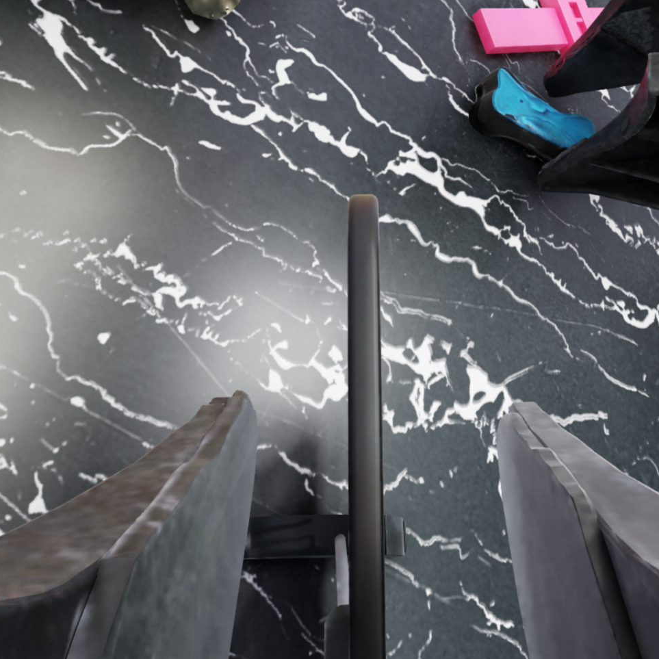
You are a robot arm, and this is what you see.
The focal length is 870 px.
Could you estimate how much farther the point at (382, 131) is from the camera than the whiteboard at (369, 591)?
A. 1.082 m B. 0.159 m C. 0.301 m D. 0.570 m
C. 0.301 m
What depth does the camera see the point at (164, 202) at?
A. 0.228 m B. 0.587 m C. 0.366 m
C. 0.366 m
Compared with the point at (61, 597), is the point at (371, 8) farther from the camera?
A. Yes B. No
A. Yes
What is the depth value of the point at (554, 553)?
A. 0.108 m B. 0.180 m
A. 0.108 m
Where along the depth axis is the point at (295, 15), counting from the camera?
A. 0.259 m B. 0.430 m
B. 0.430 m
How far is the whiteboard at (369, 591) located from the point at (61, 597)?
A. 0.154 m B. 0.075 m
B. 0.075 m
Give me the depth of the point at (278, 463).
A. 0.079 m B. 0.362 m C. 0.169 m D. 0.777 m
B. 0.362 m
